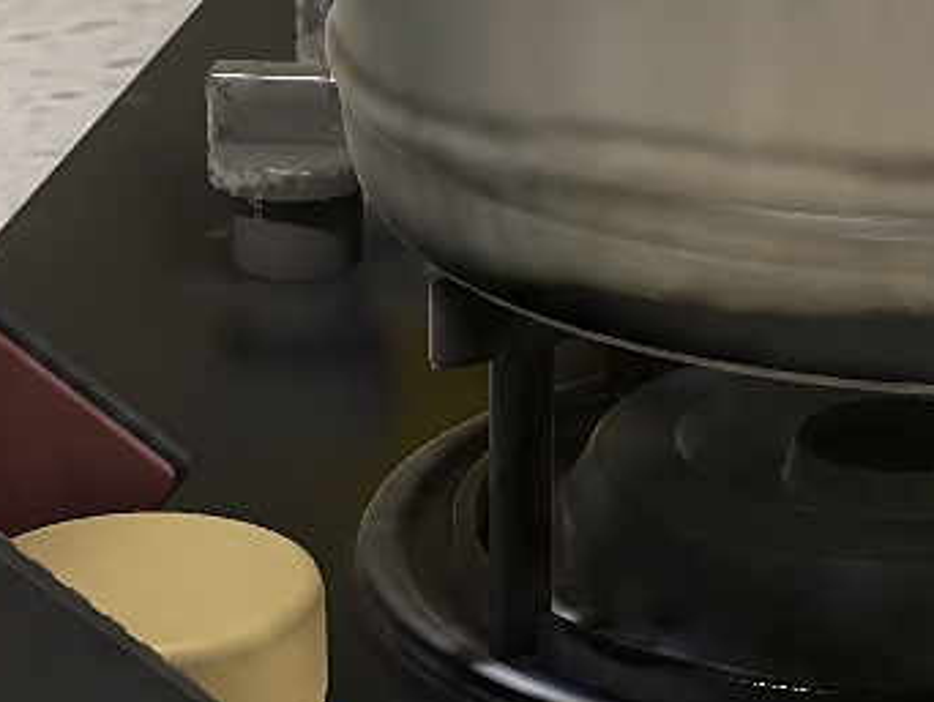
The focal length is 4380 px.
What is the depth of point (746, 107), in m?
0.685
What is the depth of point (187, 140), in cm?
110.8
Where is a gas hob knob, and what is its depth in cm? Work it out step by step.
Location: (277, 118)
Opposite edges: (285, 63), (285, 277)
Apparent span = 277 - 63 = 214 px
Physical span ≈ 4.9 cm
Distance from the camera = focal length · physical span / apparent span = 4380 · 4.9 / 214 = 100.3 cm
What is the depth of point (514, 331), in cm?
77.8
